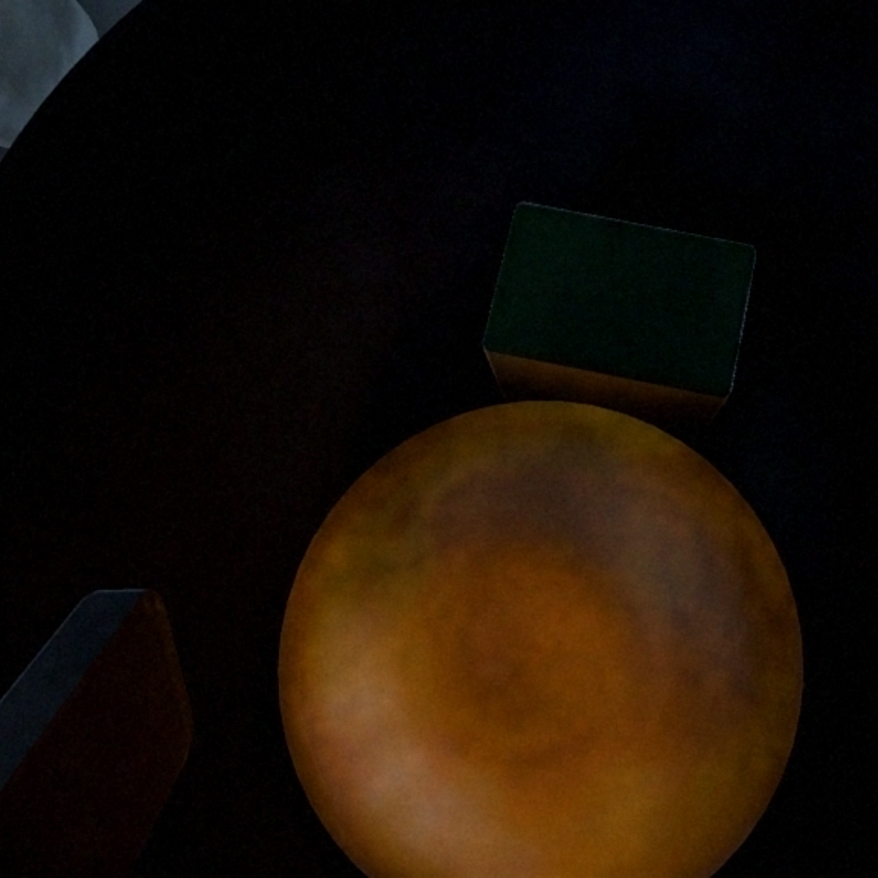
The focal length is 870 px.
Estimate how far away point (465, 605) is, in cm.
10.4
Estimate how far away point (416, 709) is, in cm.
10.2
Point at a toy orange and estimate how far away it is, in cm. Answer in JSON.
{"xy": [508, 618], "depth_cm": 10.4}
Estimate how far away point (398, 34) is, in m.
0.146
